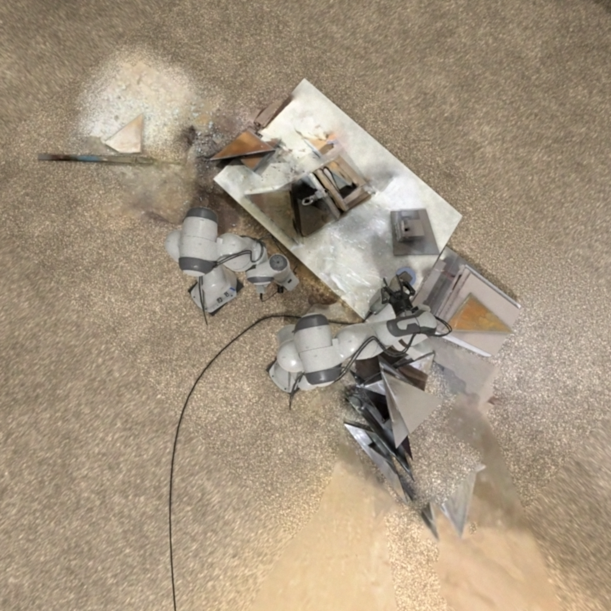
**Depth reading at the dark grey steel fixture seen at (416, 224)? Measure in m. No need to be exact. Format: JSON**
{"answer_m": 1.9}

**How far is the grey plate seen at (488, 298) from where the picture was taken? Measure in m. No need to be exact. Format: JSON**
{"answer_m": 1.8}

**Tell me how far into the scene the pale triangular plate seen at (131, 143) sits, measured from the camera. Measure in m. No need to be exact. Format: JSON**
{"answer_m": 2.1}

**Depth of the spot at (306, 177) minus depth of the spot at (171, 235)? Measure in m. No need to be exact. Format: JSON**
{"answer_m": 0.6}

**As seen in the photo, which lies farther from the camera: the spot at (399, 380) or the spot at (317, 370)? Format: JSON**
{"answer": "spot at (399, 380)"}

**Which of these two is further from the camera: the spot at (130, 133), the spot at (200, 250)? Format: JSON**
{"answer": "spot at (130, 133)"}

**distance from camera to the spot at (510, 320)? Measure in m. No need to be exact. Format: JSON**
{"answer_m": 1.8}

